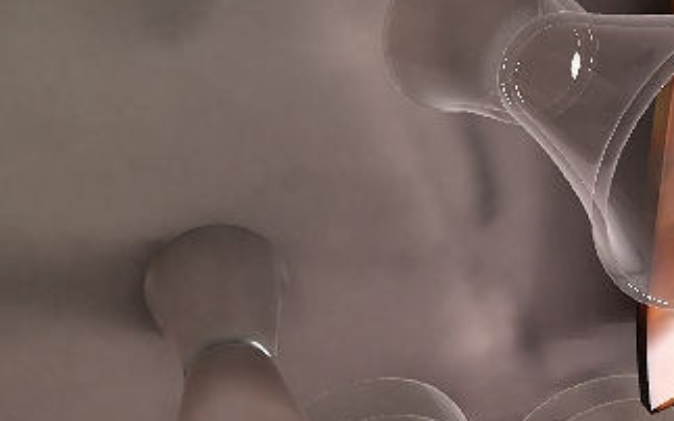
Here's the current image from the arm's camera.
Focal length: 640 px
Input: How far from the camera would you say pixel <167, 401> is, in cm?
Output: 18.7
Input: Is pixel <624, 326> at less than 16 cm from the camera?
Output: no
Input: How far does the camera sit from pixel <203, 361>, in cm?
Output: 13.2
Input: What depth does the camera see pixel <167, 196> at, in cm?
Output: 15.9
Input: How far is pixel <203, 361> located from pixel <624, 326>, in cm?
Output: 15.0
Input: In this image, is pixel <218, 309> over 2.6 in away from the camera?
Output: yes
